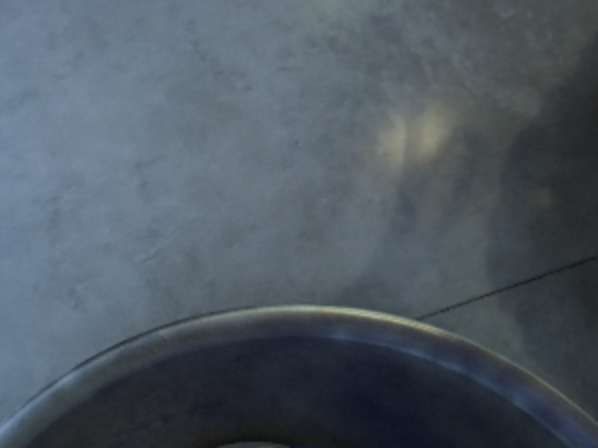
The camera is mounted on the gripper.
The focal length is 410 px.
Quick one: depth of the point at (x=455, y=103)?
21.3 cm
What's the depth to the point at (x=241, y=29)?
19.6 cm
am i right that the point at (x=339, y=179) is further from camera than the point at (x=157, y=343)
yep
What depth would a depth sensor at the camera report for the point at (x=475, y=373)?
10.4 cm
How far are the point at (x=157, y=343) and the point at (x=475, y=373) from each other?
7.4 cm
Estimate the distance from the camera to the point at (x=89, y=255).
15.5 cm
